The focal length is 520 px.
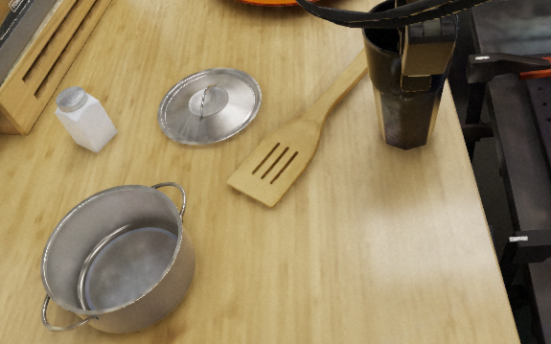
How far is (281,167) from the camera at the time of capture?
0.51 meters

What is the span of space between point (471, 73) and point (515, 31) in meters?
0.13

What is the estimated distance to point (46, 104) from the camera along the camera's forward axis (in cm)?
64.1

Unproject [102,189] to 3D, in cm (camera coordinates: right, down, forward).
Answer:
(-18.1, 1.8, 54.3)

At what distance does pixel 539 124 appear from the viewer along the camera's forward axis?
23.29 inches

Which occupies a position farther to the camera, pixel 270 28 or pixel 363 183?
pixel 270 28

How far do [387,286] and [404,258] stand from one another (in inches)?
1.17

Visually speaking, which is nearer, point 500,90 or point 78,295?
point 78,295

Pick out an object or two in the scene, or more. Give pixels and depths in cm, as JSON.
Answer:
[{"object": "wooden slotted spatula", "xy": [290, 159], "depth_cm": 51.6}, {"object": "silver pot lid", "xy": [209, 105], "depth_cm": 59.0}, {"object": "wooden slotted stand", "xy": [18, 109], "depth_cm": 59.7}, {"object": "salt shaker", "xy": [79, 124], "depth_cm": 54.0}]

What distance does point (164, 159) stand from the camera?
553mm

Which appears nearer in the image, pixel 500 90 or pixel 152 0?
pixel 500 90

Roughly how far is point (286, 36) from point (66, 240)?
13.98 inches

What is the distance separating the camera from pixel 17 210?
1.789 ft

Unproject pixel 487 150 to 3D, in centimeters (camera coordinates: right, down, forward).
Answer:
(61.3, -6.1, 148.0)

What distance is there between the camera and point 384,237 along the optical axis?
17.73 inches

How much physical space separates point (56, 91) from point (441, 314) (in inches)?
20.71

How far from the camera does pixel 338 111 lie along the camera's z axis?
0.55 m

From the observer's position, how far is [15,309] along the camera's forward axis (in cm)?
47.2
